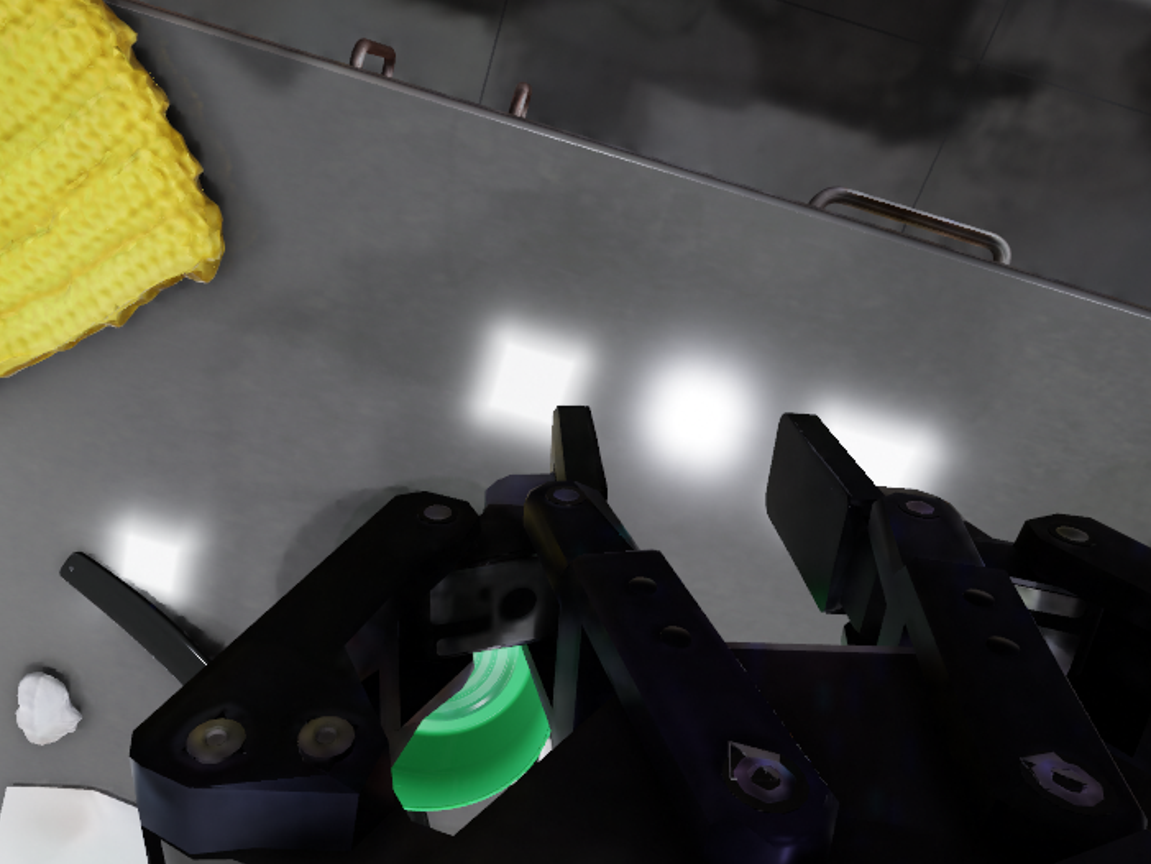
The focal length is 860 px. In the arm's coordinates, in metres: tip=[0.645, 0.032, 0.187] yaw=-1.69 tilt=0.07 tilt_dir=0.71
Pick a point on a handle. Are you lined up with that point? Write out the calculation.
Handle: pixel (1002, 252)
Going straight down, the gripper lands at: (620, 281)
Offset right in the image ≈ 0.189 m
Offset up in the image ≈ 0.002 m
Image right, in the arm's axes = (cos(yaw), sin(yaw)) = (cos(-1.69), sin(-1.69)) = (-0.119, -0.993)
Image up, in the arm's axes = (-sin(yaw), cos(yaw)) = (0.993, -0.119)
Move = offset right × image right + offset up × image up = 0.189 × (-0.119, -0.993) + 0.002 × (0.993, -0.119) = (-0.021, -0.188) m
Goal = tip + move = (0.645, 0.032) + (-0.021, -0.188) = (0.624, -0.156) m
Length of the move = √((-0.021)² + (-0.188)²) = 0.189 m
Lined up (within 0.02 m)? 0.189 ≥ 0.02, so no
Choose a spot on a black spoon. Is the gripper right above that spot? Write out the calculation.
Black spoon: pixel (92, 580)
Going straight down, the gripper lands at: (620, 281)
Offset right in the image ≈ -0.234 m
Offset up in the image ≈ -0.149 m
Image right, in the arm's axes = (cos(yaw), sin(yaw)) = (cos(-1.69), sin(-1.69)) = (-0.119, -0.993)
Image up, in the arm's axes = (-sin(yaw), cos(yaw)) = (0.993, -0.119)
Move = offset right × image right + offset up × image up = -0.234 × (-0.119, -0.993) + (-0.149) × (0.993, -0.119) = (-0.120, 0.250) m
Goal = tip + move = (0.645, 0.032) + (-0.120, 0.250) = (0.525, 0.282) m
Length of the move = √((-0.120)² + 0.250²) = 0.277 m
Lined up (within 0.02 m)? 0.277 ≥ 0.02, so no
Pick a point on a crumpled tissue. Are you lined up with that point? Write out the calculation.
Crumpled tissue: pixel (38, 693)
Going straight down, the gripper lands at: (620, 281)
Offset right in the image ≈ -0.266 m
Offset up in the image ≈ -0.209 m
Image right, in the arm's axes = (cos(yaw), sin(yaw)) = (cos(-1.69), sin(-1.69)) = (-0.119, -0.993)
Image up, in the arm's axes = (-sin(yaw), cos(yaw)) = (0.993, -0.119)
Move = offset right × image right + offset up × image up = -0.266 × (-0.119, -0.993) + (-0.209) × (0.993, -0.119) = (-0.176, 0.289) m
Goal = tip + move = (0.645, 0.032) + (-0.176, 0.289) = (0.469, 0.321) m
Length of the move = √((-0.176)² + 0.289²) = 0.338 m
Lined up (within 0.02 m)? 0.338 ≥ 0.02, so no
